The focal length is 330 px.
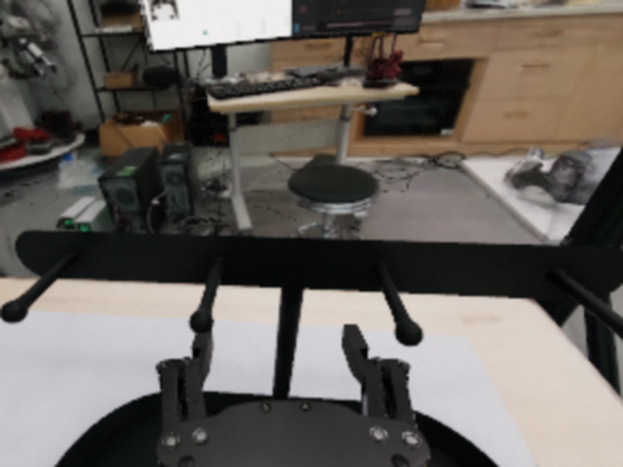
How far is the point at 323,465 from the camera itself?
102 millimetres

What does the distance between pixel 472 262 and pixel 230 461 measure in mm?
115

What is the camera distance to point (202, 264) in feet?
0.439

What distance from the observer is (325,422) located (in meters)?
0.117

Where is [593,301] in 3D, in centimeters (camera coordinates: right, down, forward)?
(8.9, 2.4, 13.5)

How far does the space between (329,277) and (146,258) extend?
0.260 feet

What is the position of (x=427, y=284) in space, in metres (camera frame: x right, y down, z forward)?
(0.042, 0.022, 0.149)

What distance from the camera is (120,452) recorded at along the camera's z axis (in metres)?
0.213

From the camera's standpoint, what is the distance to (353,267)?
0.142 meters

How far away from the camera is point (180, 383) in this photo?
0.136 meters

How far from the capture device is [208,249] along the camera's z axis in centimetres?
13.1

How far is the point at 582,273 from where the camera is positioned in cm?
15.3

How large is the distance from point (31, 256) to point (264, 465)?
13.0 cm

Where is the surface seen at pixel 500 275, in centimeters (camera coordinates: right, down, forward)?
(6.8, 1.8, 15.0)

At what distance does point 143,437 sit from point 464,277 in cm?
24.9

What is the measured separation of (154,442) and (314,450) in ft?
0.635

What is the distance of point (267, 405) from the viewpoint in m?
0.119

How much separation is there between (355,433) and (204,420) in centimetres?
5.3

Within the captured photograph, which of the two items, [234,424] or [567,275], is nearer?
[234,424]
